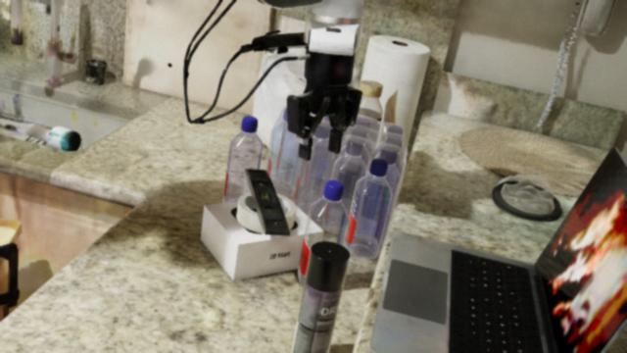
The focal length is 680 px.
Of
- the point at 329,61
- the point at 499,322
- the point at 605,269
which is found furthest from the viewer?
the point at 329,61

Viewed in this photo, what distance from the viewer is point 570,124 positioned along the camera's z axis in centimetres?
166.0

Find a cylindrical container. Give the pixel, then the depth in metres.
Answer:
(313,319), 0.895 metres

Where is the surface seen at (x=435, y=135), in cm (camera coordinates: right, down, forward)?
(27.8, -9.3, 154.7)

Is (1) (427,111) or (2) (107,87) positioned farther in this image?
(2) (107,87)

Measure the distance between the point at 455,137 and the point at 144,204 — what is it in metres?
0.715

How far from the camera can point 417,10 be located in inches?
64.74

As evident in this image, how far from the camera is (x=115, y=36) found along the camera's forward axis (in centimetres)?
185.4

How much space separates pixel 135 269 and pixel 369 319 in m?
0.418

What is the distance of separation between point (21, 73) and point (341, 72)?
3.826ft

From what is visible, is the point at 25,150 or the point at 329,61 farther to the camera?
the point at 25,150

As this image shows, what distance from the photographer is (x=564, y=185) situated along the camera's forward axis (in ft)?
4.541

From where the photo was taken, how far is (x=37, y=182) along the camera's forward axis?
1358 millimetres

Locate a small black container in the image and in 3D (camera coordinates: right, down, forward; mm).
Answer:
(97, 69), at (-574, -285, 1807)

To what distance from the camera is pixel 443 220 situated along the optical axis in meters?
1.150

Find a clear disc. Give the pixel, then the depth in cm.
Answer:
(534, 196), 126.7 cm

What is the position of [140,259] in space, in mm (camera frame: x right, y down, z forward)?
(-281, 135, 1105)

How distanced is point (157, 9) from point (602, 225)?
129.6 centimetres

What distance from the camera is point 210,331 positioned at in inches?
38.06

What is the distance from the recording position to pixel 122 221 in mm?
1206

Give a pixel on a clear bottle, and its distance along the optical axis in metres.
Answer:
(370,210), 1.181 metres
